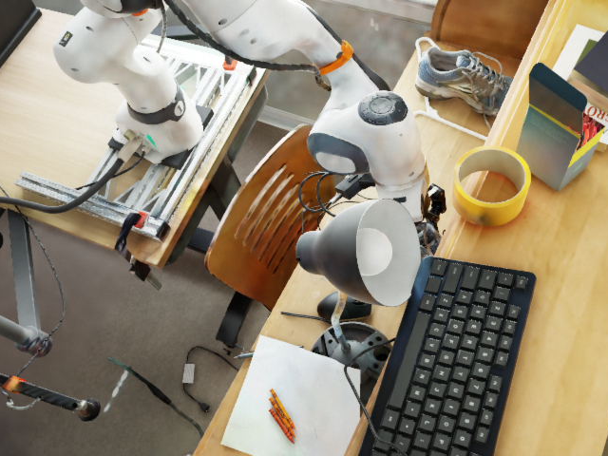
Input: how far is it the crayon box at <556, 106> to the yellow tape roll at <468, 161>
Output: The crayon box at <556, 106> and the yellow tape roll at <468, 161> are 0.142 m apart.
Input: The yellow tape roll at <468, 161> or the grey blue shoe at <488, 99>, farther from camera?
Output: In this photo, of the yellow tape roll at <468, 161> and the grey blue shoe at <488, 99>, the more distant one is the grey blue shoe.
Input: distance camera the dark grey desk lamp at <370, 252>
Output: The range from the camera to the dark grey desk lamp at <370, 252> is 0.673 m.
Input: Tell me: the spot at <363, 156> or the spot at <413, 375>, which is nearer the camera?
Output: Comparing how far the spot at <363, 156> and the spot at <413, 375> are from the camera, the nearer is the spot at <413, 375>.
